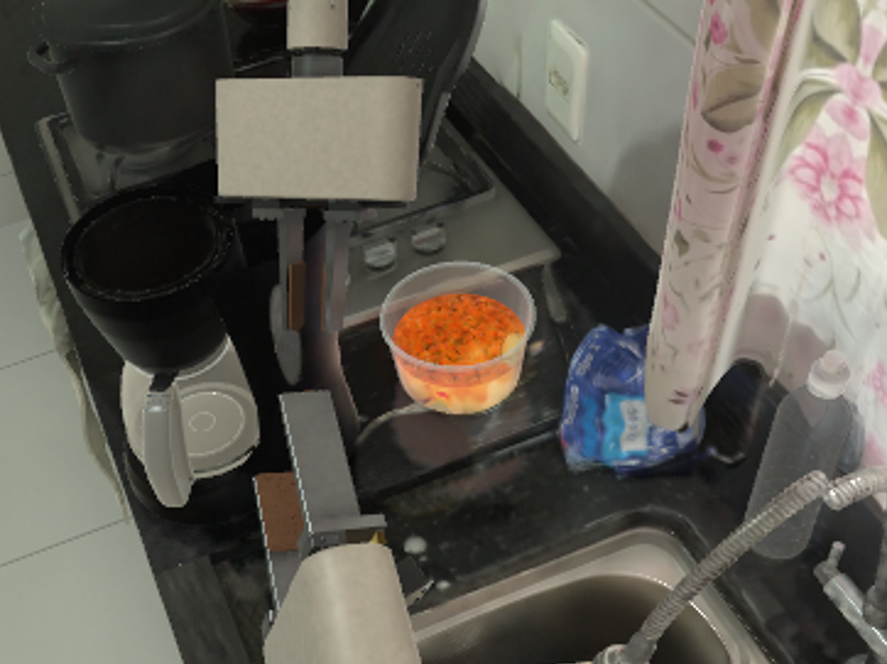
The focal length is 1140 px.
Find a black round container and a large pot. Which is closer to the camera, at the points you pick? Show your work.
Black round container: pixel (153, 246), depth ≈ 105.6 cm
Large pot: pixel (123, 91), depth ≈ 142.4 cm
Compare the depths: 105.6 < 142.4
Closer to the camera: black round container
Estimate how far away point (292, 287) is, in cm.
83.7
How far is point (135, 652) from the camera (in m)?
2.123
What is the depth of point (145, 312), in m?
0.948
